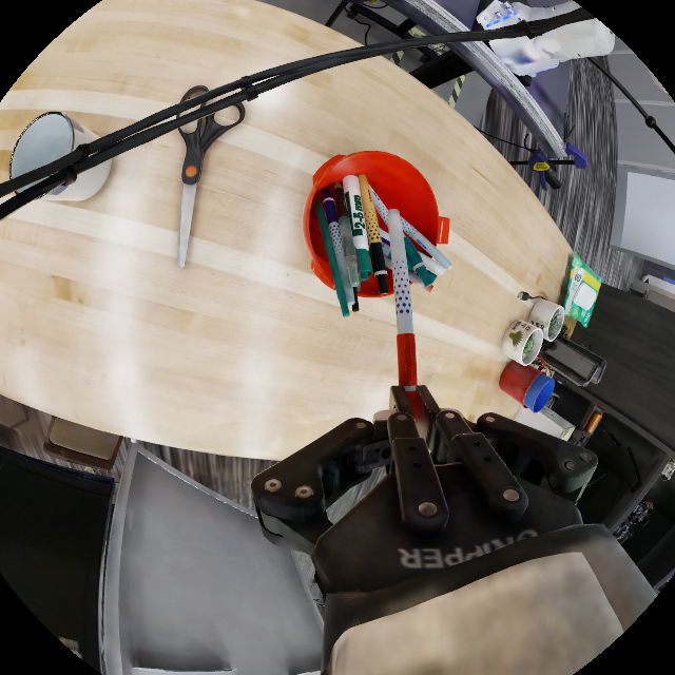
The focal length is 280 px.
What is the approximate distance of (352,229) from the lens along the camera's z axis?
0.846ft

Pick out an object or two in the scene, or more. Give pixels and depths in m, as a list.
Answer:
- white pot [554,319]: 0.482 m
- scissors [189,173]: 0.215 m
- writing utensil [349,246]: 0.243 m
- marker [405,317]: 0.163 m

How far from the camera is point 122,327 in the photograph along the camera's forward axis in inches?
10.05

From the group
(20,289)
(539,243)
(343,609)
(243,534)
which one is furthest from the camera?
(243,534)

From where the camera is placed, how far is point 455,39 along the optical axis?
66 mm

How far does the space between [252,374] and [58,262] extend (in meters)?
0.279

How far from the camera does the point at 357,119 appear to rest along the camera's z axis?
260 millimetres

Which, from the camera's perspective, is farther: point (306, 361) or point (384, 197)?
point (306, 361)

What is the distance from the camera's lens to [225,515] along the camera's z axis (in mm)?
1265

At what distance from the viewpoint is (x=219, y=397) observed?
33.2 centimetres

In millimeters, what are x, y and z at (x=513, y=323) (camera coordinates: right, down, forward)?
(345, -28, 484)

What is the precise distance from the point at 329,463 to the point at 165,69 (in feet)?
1.247

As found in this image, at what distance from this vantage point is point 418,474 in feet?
0.247

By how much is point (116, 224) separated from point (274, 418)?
1.025 ft

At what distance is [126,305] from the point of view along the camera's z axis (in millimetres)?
249

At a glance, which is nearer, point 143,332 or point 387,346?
point 143,332

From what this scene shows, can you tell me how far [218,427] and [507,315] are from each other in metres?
0.533

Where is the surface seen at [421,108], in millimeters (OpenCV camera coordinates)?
(110, -301, 275)
